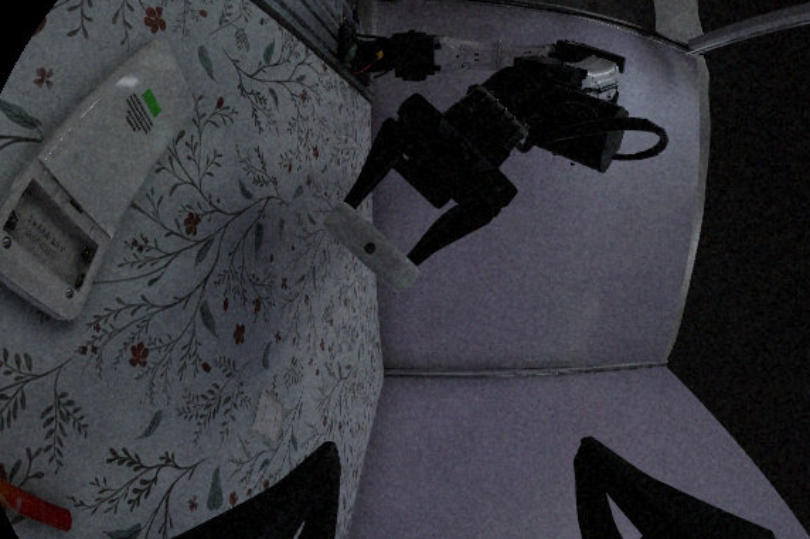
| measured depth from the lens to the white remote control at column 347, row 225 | 146 millimetres |
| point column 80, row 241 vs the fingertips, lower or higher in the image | higher |
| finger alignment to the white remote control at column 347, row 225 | left: 49 millimetres, up: 67 millimetres |
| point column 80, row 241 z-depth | 80 millimetres |
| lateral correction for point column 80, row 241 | left: 158 millimetres |
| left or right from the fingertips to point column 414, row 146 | left |
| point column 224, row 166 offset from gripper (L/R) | left: 163 millimetres |
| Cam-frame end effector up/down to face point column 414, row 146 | up |
